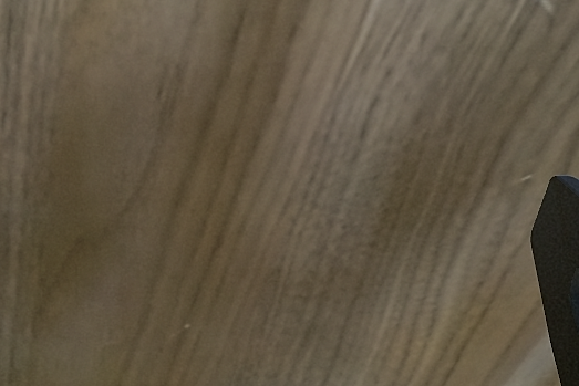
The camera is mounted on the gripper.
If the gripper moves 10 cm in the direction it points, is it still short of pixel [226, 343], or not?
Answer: no
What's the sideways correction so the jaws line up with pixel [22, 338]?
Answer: 9 cm left, roughly.
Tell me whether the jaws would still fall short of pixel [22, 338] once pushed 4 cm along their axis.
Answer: yes
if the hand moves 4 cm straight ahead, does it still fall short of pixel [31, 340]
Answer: yes
